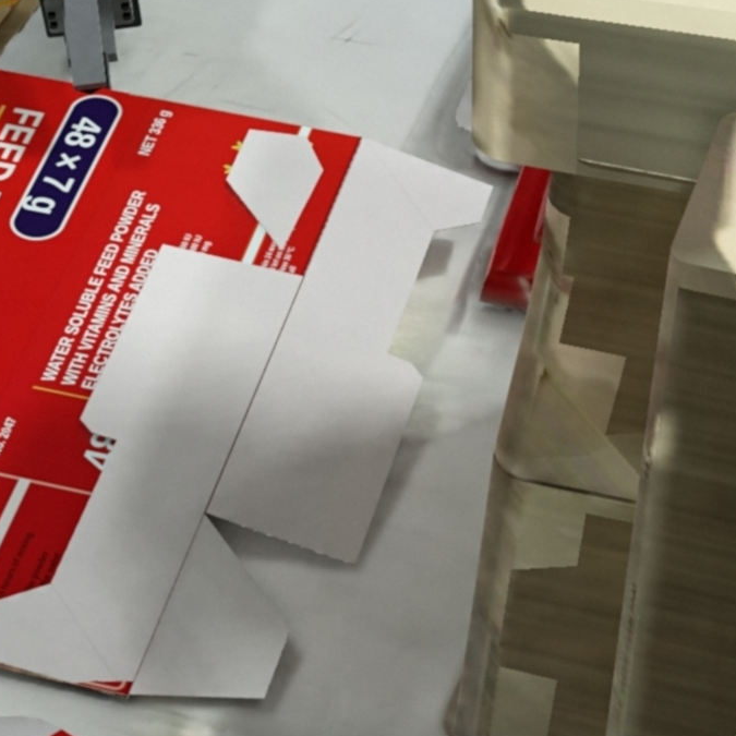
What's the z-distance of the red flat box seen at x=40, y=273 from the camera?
The depth of the red flat box seen at x=40, y=273 is 1.30 m.
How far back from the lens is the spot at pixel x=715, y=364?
Looking through the camera, the spot at pixel x=715, y=364 is about 0.89 m away.
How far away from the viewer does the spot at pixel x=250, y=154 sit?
In this image, the depth of the spot at pixel x=250, y=154 is roughly 1.35 m.
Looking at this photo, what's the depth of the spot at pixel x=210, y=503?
The camera sees the spot at pixel x=210, y=503 at a depth of 1.21 m.
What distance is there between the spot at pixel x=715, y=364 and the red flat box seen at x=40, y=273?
The actual distance between the spot at pixel x=715, y=364 and the red flat box seen at x=40, y=273 is close to 0.47 m.
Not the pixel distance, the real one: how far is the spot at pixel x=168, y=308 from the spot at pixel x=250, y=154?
The actual distance between the spot at pixel x=168, y=308 and the spot at pixel x=250, y=154 is close to 0.10 m.
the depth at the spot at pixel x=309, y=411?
The depth at the spot at pixel x=309, y=411 is 1.25 m.
